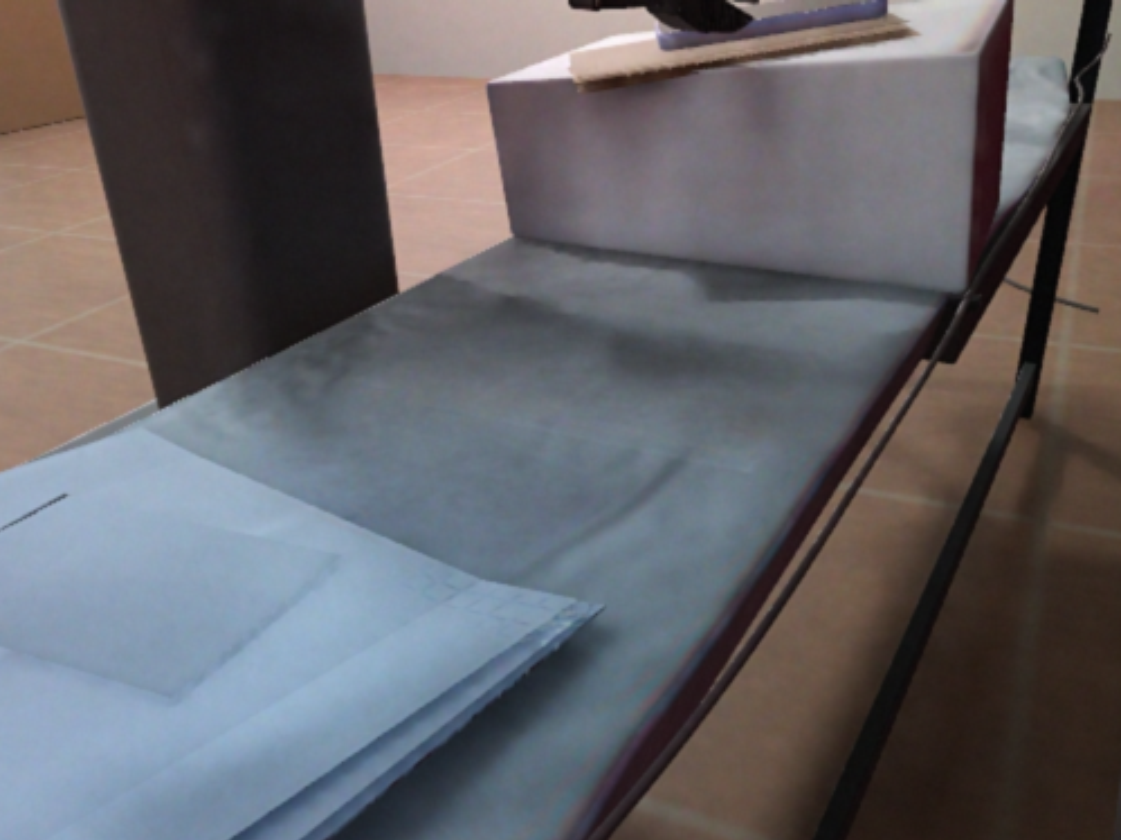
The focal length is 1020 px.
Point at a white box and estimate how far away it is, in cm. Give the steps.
Position in the image: (699, 174)
Edges: (490, 110), (1003, 148)
Span in pixels = sqrt((1003 - 490)^2 + (148 - 110)^2) = 514 px
Actual span ≈ 38.0 cm
Depth = focal length * actual span / span in pixels = 1020 * 38.0 / 514 = 75.4 cm
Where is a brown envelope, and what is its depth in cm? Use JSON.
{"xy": [616, 57], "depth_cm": 76.0}
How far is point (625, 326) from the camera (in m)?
0.672
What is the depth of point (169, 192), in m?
0.680
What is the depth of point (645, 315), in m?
0.689
